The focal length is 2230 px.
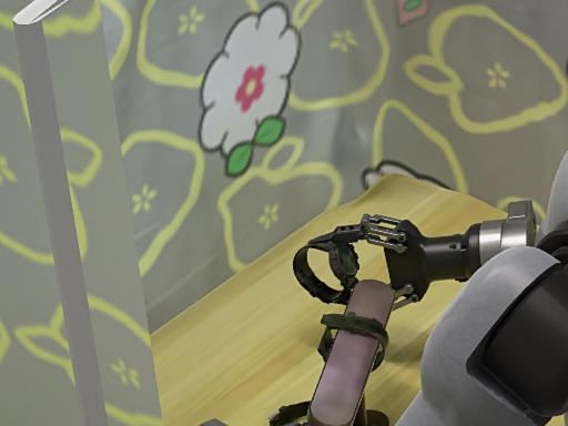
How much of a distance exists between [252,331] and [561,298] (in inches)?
37.58

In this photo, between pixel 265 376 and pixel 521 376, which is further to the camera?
pixel 265 376

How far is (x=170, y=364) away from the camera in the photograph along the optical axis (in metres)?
2.604

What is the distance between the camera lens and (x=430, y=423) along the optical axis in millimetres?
1771

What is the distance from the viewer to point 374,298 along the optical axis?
7.974ft

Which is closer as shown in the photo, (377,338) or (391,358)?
(377,338)

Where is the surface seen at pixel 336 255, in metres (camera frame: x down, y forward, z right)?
(0.048, 2.487, 0.059)

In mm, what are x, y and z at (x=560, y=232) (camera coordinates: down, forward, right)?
(16, 1799, 223)

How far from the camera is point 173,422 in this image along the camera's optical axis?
8.257ft

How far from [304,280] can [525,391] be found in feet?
2.726

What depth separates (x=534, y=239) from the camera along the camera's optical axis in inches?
97.83

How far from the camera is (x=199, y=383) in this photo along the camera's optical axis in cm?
257.1

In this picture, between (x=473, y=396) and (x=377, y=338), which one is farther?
(x=377, y=338)

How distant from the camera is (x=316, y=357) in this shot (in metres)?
2.592

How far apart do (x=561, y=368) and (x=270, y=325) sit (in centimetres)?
96.9

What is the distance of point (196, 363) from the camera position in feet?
8.536

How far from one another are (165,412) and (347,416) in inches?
12.80

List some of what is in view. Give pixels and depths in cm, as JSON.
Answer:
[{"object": "watch stand", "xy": [350, 364], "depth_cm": 233.9}, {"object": "dark watch", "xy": [306, 275], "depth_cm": 255.2}]
